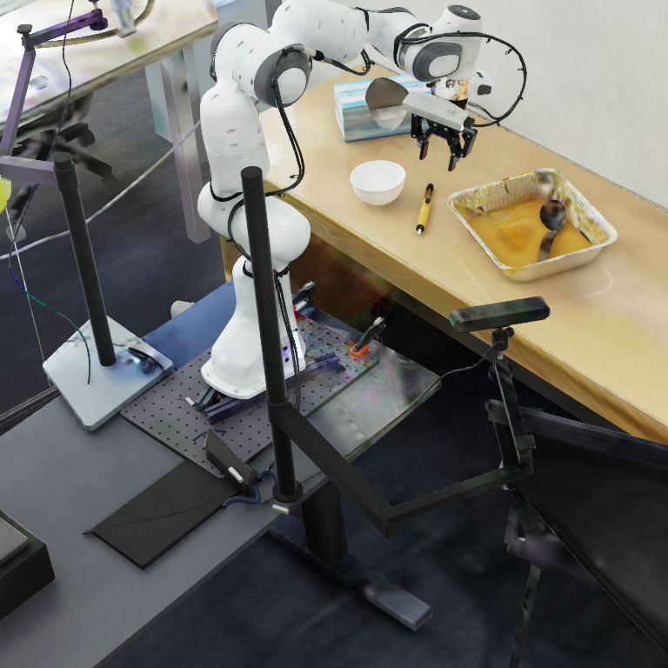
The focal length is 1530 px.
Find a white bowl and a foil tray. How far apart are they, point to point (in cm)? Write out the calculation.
White bowl: pixel (379, 179), depth: about 351.2 cm
Foil tray: pixel (504, 212), depth: about 340.8 cm
Gap across the image: about 28.6 cm
Depth gap = 351.2 - 340.8 = 10.4 cm
Straight-line distance = sqrt(gap across the image^2 + depth gap^2) = sqrt(28.6^2 + 10.4^2) = 30.4 cm
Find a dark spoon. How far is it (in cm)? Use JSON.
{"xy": [549, 210], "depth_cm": 337.3}
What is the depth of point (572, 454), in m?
2.75
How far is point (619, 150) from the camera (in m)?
3.45
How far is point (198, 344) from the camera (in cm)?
325.0
